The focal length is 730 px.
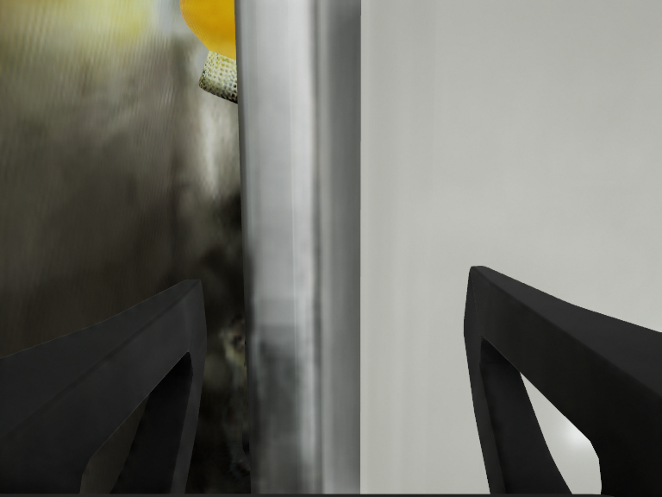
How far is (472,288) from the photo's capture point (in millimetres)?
128

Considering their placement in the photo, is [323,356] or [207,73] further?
[207,73]

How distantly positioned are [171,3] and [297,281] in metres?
0.222

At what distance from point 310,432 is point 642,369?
0.062 meters

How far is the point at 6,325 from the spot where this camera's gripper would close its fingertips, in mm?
76

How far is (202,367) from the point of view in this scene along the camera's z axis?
0.437ft

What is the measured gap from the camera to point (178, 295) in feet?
0.381

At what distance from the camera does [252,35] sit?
0.342ft

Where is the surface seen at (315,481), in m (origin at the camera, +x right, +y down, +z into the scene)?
(-0.003, 0.038, 0.121)

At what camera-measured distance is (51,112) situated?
0.589 feet

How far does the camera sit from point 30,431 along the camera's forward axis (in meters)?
0.064

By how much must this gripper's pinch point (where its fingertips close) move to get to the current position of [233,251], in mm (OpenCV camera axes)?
(-47, -9, 211)

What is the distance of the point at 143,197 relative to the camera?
273 millimetres

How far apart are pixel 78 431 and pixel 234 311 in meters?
0.280

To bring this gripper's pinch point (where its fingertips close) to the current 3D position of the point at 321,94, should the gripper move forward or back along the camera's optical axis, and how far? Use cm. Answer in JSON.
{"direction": "back", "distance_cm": 2.5}

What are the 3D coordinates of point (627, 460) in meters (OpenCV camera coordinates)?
(0.027, 0.020, 0.068)

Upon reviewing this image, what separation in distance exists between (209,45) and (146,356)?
20.6 centimetres

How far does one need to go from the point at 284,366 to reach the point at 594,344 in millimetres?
52

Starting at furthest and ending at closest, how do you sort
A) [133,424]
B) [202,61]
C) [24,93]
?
[202,61] > [133,424] > [24,93]

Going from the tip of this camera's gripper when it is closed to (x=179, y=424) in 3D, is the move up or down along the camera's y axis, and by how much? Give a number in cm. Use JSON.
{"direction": "down", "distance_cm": 1.8}

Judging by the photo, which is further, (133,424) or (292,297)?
(133,424)

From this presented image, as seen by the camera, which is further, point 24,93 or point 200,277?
point 200,277

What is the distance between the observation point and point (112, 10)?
0.224m

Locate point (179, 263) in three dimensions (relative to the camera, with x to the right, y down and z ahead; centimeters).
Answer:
(-6.8, 0.7, 33.0)

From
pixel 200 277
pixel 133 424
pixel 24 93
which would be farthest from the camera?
pixel 200 277

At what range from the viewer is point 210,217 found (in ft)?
1.109
